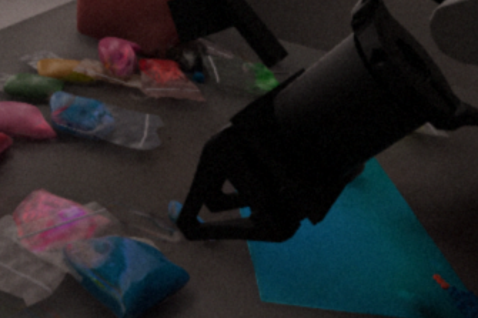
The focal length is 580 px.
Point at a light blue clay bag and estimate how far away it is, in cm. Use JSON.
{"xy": [80, 123], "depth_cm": 45.1}
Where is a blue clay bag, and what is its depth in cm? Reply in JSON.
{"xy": [133, 291], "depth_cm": 29.6}
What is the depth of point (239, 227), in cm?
32.2
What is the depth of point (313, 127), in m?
0.28
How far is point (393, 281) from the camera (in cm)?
37.7
